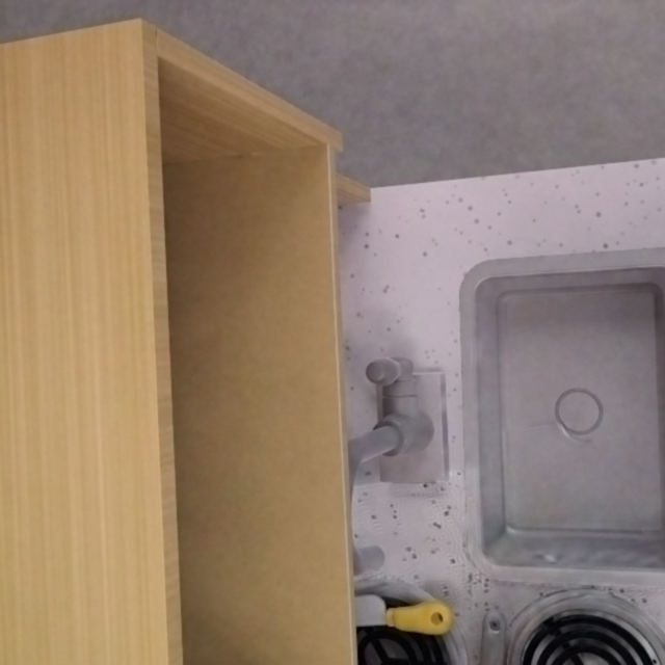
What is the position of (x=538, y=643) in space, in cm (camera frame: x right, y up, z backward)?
(16.4, -24.8, -74.5)

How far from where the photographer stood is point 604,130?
1.324 meters

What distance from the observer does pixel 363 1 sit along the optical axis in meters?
1.447

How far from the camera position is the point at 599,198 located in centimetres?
74.4

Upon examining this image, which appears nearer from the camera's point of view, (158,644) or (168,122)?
(158,644)

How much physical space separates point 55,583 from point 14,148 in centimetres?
18.2

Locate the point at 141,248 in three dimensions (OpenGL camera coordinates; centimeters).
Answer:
(-7.6, 3.3, -37.1)

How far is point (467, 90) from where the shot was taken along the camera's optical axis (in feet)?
4.566

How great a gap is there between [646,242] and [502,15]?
0.753m

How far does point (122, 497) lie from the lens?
375 mm

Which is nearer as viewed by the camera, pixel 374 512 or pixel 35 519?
pixel 35 519

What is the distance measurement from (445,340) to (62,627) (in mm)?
467

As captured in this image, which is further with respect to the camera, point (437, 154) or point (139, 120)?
point (437, 154)

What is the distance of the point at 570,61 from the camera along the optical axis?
1340 mm

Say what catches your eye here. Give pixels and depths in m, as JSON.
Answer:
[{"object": "tap lever", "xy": [387, 371], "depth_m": 0.704}, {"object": "knife", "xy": [414, 619], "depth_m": 0.762}]

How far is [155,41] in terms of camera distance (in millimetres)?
380

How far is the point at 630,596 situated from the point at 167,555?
48.8cm

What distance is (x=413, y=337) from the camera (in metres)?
0.798
